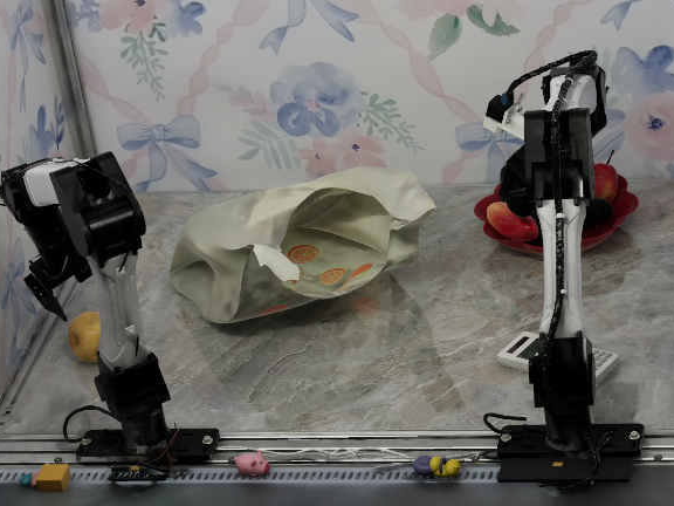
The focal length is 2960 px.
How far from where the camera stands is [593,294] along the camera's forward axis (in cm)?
445.0

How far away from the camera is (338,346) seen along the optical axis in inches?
174.32

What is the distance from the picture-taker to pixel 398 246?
4.471 meters

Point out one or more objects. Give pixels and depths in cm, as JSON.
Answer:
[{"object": "cream bag", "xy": [317, 252], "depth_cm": 467.5}, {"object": "pink pig toy", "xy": [250, 462], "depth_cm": 414.2}]

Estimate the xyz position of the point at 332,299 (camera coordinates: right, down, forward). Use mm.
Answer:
(-6, 71, 4549)

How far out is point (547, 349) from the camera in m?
4.032

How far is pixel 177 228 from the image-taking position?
4.812 metres

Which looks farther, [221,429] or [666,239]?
[666,239]

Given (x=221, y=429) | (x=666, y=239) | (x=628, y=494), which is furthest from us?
(x=666, y=239)

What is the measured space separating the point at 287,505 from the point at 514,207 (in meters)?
0.657

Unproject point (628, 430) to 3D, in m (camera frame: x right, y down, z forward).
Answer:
(0.404, 0.245, 4.095)

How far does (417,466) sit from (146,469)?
0.402 meters

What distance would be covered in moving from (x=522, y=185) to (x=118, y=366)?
706 millimetres

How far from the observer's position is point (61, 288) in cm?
480.3

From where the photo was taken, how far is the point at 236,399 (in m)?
4.338

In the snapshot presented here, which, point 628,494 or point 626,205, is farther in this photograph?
point 626,205

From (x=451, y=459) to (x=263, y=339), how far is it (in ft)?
1.636

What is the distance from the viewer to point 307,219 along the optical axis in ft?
15.546
